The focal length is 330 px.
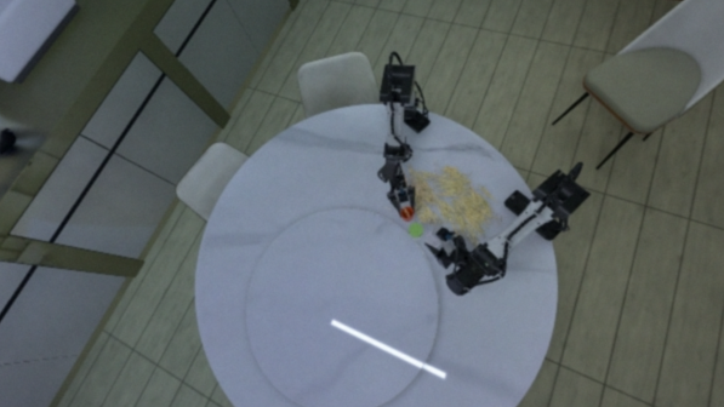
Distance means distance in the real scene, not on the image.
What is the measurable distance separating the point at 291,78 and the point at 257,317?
1935 millimetres

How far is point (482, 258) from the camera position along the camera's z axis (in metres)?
0.871

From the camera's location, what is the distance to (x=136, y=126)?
1.827 m

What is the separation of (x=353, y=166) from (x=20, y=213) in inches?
60.91

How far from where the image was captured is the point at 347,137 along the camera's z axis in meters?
1.394

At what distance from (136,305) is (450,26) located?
294.6cm

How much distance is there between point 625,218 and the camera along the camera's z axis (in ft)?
6.026

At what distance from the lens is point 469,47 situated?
2352 millimetres

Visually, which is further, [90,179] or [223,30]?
[223,30]

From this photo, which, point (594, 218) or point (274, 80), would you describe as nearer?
point (594, 218)

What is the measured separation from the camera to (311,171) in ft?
4.491

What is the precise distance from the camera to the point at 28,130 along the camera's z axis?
1.495 metres

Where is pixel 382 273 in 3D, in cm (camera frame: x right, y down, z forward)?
(7.3, 24.9, 116.3)

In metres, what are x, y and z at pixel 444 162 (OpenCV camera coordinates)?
(0.325, -0.161, 1.291)

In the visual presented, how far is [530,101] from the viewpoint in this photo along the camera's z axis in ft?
7.049

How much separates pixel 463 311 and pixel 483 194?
1.422ft

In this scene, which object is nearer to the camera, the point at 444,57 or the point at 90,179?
the point at 90,179
